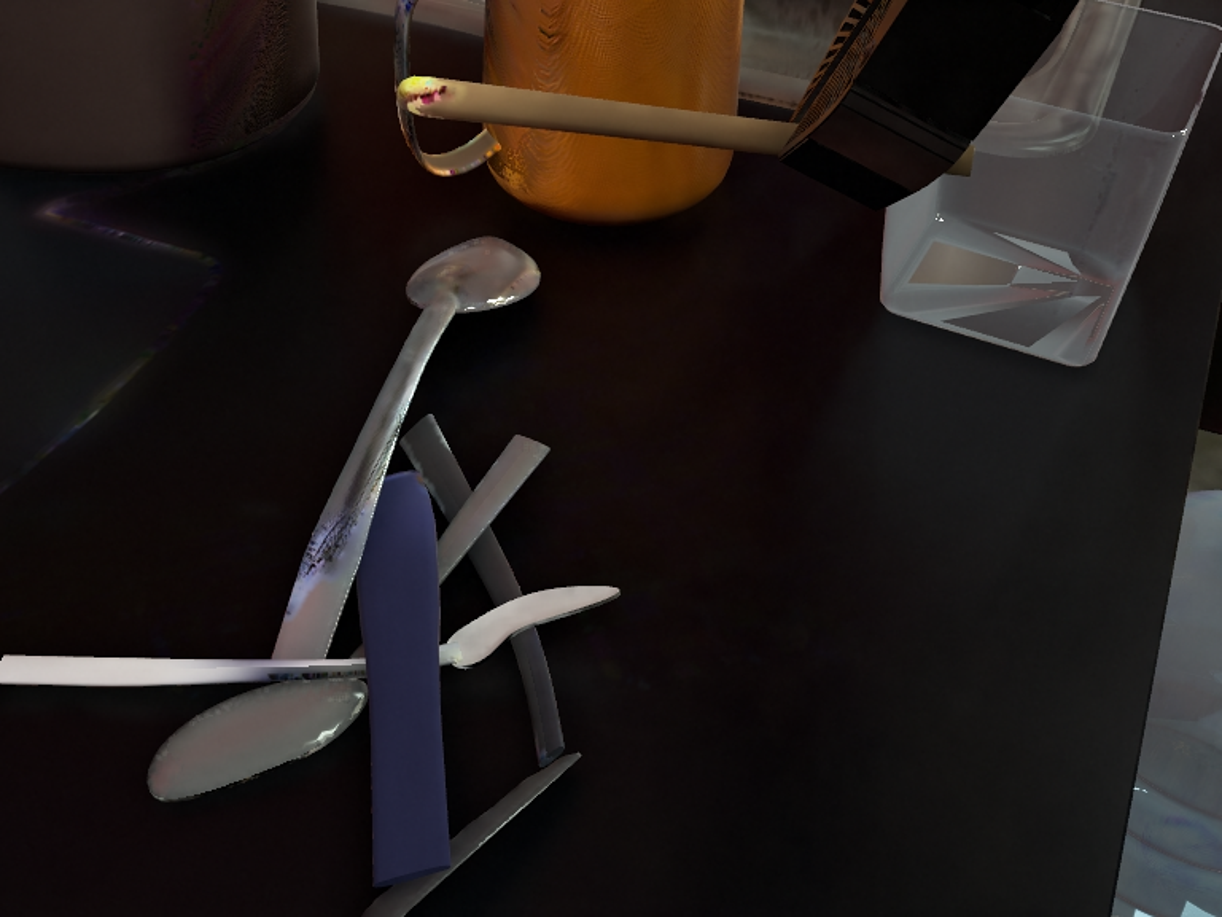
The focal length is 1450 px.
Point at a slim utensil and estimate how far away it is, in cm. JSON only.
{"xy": [404, 897], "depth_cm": 26.9}
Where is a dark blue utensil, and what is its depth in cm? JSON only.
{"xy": [393, 530], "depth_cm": 35.2}
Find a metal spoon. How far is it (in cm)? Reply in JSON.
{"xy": [455, 274], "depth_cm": 41.6}
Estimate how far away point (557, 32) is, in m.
0.429
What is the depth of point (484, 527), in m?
0.356
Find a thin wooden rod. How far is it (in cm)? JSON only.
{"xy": [592, 115], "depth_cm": 33.7}
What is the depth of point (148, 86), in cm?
46.4
